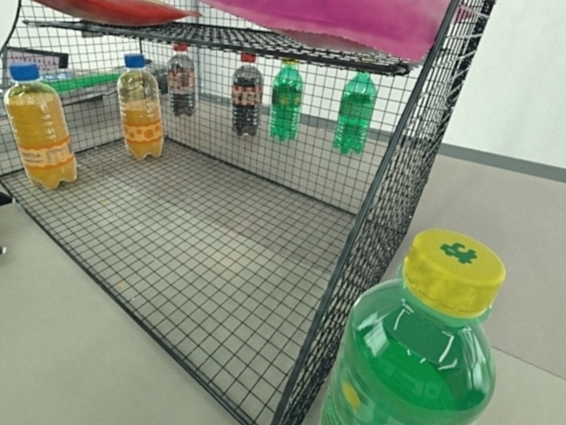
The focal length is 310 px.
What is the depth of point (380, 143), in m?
0.627
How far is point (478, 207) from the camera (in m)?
0.434
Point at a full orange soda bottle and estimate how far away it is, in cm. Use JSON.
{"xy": [47, 156], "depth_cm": 40.8}
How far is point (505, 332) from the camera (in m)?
0.265
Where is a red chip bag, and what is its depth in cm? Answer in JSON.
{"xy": [74, 3], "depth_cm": 32.4}
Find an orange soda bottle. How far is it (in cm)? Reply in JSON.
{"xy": [142, 88], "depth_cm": 46.6}
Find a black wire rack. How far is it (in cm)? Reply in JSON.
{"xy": [402, 123], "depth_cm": 14.2}
